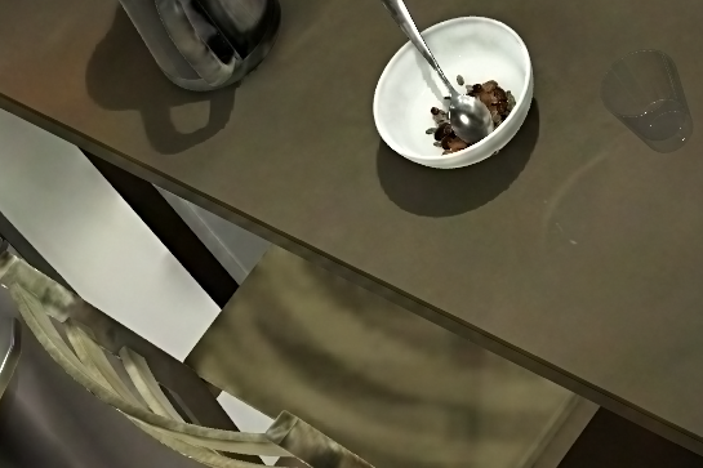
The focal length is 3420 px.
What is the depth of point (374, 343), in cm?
361.9
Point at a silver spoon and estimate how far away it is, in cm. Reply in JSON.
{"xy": [476, 124], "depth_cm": 329.1}
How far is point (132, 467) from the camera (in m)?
4.103
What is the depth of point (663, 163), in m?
3.202
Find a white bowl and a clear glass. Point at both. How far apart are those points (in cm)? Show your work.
White bowl: at (481, 49), depth ≈ 333.0 cm
Clear glass: at (654, 101), depth ≈ 321.6 cm
Difference across the image ≈ 16.2 cm
Depth difference = 333.0 − 321.6 = 11.4 cm
Straight-line distance = √(difference across the image² + depth difference²) = √(16.2² + 11.4²) = 19.8 cm
